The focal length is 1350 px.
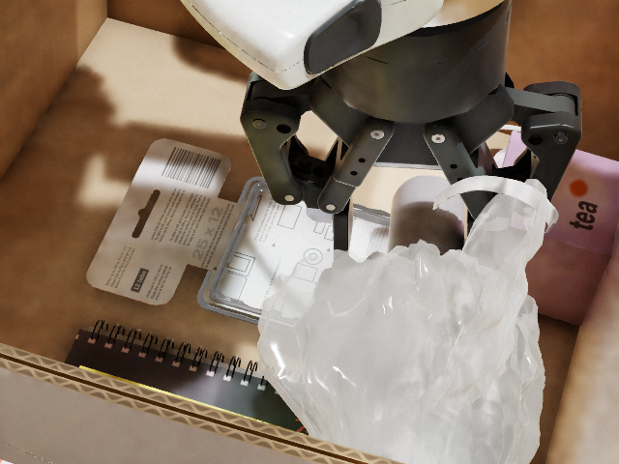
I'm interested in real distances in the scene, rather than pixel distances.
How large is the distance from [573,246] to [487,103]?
0.441 feet

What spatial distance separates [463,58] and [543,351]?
0.23 meters

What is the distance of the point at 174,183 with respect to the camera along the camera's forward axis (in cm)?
69.4

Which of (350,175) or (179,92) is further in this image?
(179,92)

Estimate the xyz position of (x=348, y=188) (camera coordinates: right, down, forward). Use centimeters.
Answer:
(1.7, -1.9, 58.6)

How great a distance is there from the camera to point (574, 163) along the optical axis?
0.68m

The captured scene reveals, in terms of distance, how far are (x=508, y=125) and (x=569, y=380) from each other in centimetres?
16.1

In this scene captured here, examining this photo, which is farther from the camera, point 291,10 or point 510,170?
point 510,170

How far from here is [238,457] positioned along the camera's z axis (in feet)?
1.14

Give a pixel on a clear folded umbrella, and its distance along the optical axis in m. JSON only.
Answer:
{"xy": [411, 321], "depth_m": 0.552}

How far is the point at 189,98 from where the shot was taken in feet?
2.50

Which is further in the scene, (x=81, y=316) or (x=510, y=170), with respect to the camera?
(x=81, y=316)

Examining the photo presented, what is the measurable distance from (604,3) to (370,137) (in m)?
0.20

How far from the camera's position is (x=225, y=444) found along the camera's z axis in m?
0.34

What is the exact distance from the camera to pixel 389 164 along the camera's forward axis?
57.5 centimetres

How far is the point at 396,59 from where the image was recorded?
1.606 ft

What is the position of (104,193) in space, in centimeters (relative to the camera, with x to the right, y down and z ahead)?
(-10.8, -2.0, 71.2)

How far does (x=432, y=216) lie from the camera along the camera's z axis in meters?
0.63
